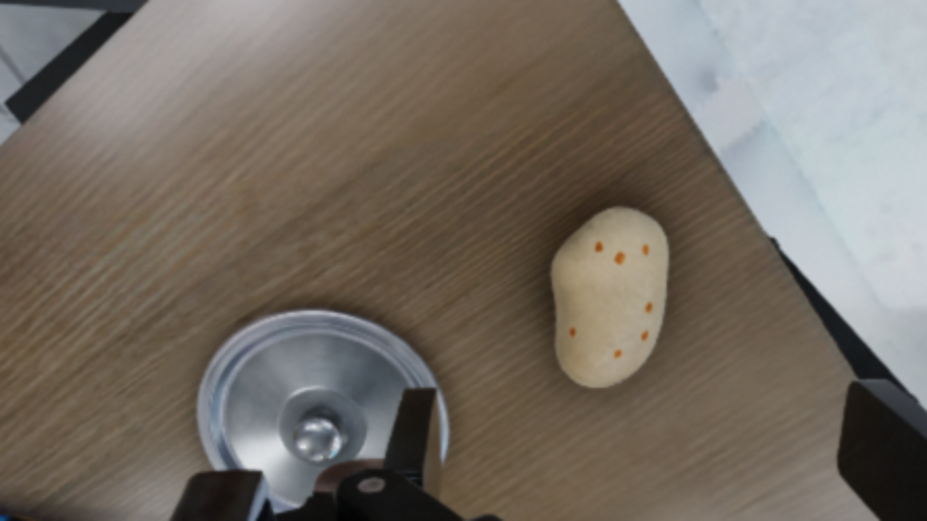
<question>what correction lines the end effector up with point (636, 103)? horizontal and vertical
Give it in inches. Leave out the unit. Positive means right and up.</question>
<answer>[+1, +2]</answer>
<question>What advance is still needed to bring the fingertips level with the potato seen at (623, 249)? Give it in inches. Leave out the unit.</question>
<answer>3</answer>
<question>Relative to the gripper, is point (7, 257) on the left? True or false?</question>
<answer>True</answer>
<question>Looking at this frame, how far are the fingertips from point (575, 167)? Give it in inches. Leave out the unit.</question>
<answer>4</answer>
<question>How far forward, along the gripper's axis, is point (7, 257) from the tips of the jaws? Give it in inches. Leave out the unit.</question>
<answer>4</answer>
